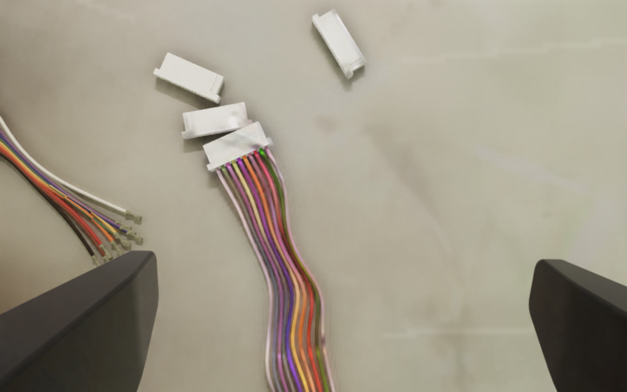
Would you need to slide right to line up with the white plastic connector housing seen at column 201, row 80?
Nope.
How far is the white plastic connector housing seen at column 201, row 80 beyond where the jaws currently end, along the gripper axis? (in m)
0.116 m.
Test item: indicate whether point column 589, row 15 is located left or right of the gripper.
Right.
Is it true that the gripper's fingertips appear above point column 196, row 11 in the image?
Nope.
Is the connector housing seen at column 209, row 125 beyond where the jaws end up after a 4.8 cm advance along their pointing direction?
Yep.
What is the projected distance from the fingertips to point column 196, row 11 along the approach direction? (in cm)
13.0 cm.
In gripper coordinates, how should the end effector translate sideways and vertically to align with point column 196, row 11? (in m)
Left 0.043 m; up 0.035 m.
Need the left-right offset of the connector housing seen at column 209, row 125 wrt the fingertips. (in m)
Left 0.038 m.
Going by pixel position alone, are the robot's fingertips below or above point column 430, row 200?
Below.
